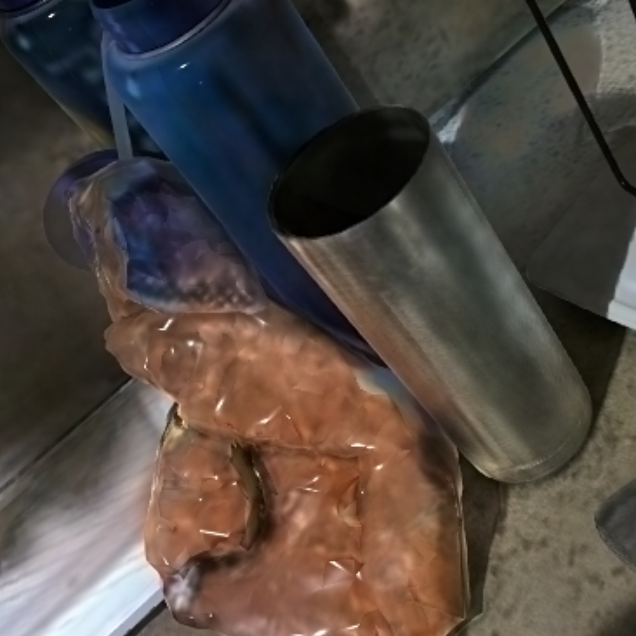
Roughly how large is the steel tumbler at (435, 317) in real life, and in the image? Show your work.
True size ≈ 19.7 cm
Opposite edges: (322, 128), (532, 479)
Apparent size = √((532 − 322)² + (479 − 128)²) = 409 px
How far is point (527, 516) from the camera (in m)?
0.53
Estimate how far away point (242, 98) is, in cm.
46.3
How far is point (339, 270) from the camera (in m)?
0.44
